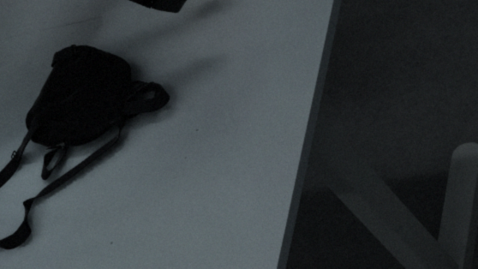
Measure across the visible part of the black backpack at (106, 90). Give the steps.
True size ≈ 18.8 cm
Opposite edges: (75, 146), (124, 60)
Apparent size = √((124 − 75)² + (146 − 60)²) = 99 px
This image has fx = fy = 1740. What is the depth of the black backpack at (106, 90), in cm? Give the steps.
Depth = focal length × true size ÷ apparent size = 1740 × 18.8 ÷ 99 = 330.4 cm
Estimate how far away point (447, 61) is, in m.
3.926
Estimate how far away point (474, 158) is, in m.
3.671
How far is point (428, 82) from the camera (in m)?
3.921
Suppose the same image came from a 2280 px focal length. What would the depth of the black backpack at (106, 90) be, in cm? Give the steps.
Depth = focal length × true size ÷ apparent size = 2280 × 18.8 ÷ 99 = 433.0 cm
